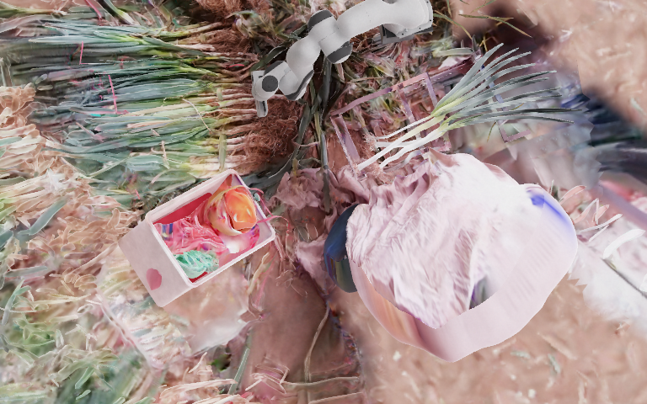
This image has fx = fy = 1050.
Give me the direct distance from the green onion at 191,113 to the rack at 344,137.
The Euclidean distance from the green onion at 191,113 to the rack at 344,137 measures 0.69 metres.

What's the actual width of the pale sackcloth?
Side to side, the width of the pale sackcloth is about 0.85 metres.

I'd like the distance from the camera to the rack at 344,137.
The photo places the rack at 344,137 at a depth of 4.55 metres.

